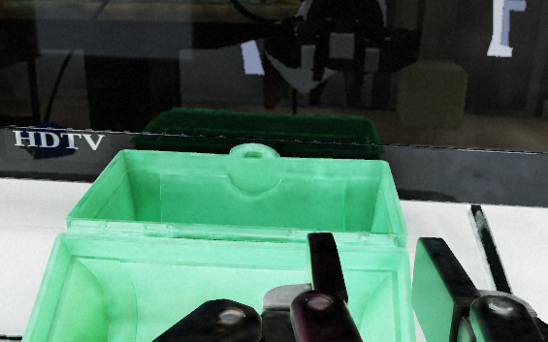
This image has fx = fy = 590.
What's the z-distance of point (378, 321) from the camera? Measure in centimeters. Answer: 23.1
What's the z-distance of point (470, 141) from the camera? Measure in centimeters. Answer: 30.2
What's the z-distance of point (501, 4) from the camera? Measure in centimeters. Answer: 27.8
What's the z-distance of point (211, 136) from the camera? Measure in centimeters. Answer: 31.0
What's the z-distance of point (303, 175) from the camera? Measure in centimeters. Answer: 30.5
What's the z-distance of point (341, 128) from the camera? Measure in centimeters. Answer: 30.5
